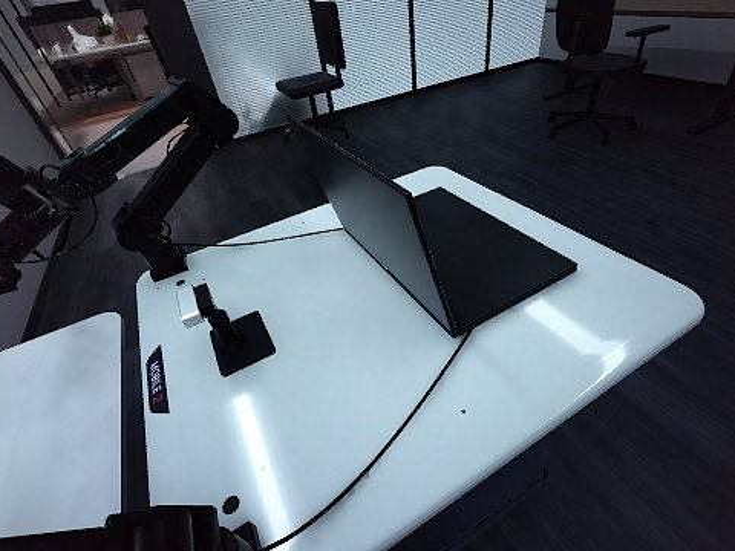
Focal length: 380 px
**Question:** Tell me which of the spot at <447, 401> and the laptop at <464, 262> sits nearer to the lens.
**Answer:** the spot at <447, 401>

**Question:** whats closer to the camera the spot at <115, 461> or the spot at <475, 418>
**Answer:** the spot at <475, 418>

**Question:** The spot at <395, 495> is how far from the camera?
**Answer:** 401mm

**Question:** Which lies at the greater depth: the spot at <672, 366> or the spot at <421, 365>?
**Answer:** the spot at <672, 366>

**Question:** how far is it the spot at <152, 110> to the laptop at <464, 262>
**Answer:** 592mm

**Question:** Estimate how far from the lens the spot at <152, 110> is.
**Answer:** 648mm

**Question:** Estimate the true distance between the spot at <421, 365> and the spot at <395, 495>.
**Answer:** 171mm

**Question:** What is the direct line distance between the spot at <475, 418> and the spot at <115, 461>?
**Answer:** 531mm

